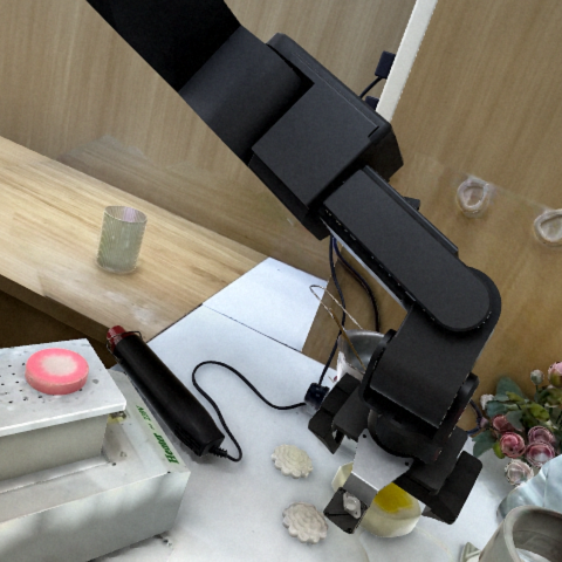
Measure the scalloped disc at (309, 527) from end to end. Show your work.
Physical size ≈ 4.5 cm
Edge pixels: (287, 508), (323, 539)
Size in the image = √((323 - 287)² + (539 - 508)²) = 48 px
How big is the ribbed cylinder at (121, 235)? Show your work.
Physical size ≈ 11.2 cm
Edge pixels: (114, 271), (127, 207)
Size in the image = √((127 - 114)² + (271 - 207)²) = 65 px
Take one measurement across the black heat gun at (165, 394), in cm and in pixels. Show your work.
Physical size ≈ 4.2 cm
Edge pixels: (152, 406), (181, 382)
Size in the image = √((181 - 152)² + (406 - 382)²) = 38 px
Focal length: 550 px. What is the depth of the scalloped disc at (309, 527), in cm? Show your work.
Depth = focal length · physical size / size in the image = 550 · 4.5 / 48 = 51.6 cm
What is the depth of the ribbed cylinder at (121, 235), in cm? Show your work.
Depth = focal length · physical size / size in the image = 550 · 11.2 / 65 = 94.8 cm
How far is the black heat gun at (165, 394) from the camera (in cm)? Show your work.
Depth = focal length · physical size / size in the image = 550 · 4.2 / 38 = 60.8 cm
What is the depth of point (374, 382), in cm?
41.2
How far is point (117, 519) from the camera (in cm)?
43.8
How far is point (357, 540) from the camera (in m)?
0.555
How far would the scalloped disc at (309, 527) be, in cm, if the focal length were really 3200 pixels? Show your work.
Depth = focal length · physical size / size in the image = 3200 · 4.5 / 48 = 300.0 cm
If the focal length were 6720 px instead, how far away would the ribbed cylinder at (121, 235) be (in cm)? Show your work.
Depth = focal length · physical size / size in the image = 6720 · 11.2 / 65 = 1157.9 cm
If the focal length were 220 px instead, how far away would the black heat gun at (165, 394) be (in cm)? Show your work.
Depth = focal length · physical size / size in the image = 220 · 4.2 / 38 = 24.3 cm
